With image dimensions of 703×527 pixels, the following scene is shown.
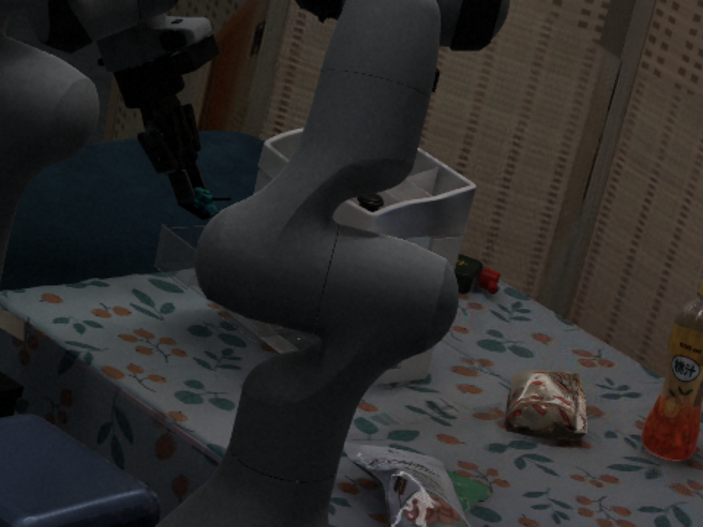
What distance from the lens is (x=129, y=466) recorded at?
3.595 metres

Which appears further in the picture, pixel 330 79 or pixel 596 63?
pixel 596 63

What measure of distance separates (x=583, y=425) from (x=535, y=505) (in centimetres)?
20.5

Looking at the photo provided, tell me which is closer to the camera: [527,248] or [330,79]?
[330,79]

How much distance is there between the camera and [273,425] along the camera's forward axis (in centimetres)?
311.3

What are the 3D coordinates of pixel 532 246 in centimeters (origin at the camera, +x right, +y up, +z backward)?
(24.8, 2.3, -442.0)

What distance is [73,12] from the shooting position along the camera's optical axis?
3.635m

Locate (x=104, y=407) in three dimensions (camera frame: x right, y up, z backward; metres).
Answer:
(-0.276, -0.162, -3.615)

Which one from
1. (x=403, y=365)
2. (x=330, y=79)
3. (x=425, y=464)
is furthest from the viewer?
(x=403, y=365)

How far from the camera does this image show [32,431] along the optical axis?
3369 millimetres

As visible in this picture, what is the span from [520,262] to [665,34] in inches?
15.83

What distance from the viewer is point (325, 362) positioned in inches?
121.67

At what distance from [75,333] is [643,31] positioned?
98.2cm

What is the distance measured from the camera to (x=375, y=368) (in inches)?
121.87

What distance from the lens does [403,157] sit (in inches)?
121.70

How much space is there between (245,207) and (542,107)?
4.368 feet

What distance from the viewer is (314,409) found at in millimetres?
3103
